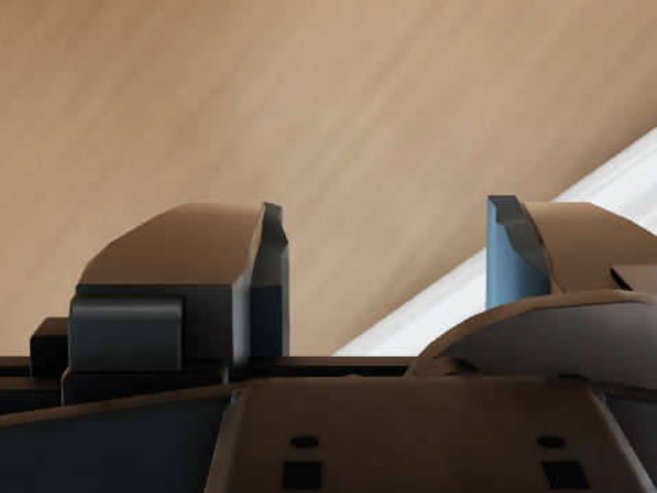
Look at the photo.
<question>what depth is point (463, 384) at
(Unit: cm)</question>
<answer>9.6 centimetres.</answer>
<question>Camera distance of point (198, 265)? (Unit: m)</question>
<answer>0.119 metres.</answer>
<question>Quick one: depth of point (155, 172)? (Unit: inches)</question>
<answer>8.9 inches.</answer>
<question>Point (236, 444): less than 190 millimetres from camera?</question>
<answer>Yes.</answer>
